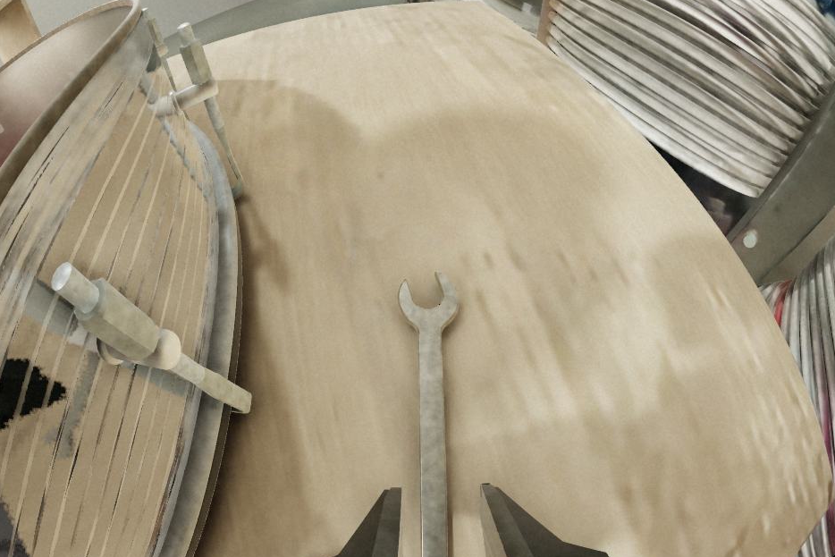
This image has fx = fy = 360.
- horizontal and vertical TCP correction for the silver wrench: 0.1 cm to the left / 0.2 cm up
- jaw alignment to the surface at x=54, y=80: 24.4 cm to the left / 16.9 cm up
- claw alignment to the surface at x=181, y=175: 7.4 cm to the left / 7.8 cm up
